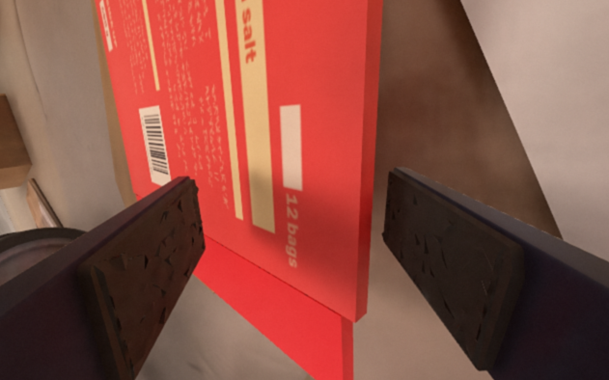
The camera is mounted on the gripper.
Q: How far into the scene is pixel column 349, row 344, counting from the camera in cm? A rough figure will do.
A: 9
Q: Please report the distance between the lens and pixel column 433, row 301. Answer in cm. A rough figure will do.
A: 6
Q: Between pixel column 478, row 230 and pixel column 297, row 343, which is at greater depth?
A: pixel column 297, row 343
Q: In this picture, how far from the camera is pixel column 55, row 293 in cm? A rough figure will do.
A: 3
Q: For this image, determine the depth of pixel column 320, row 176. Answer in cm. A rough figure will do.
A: 8
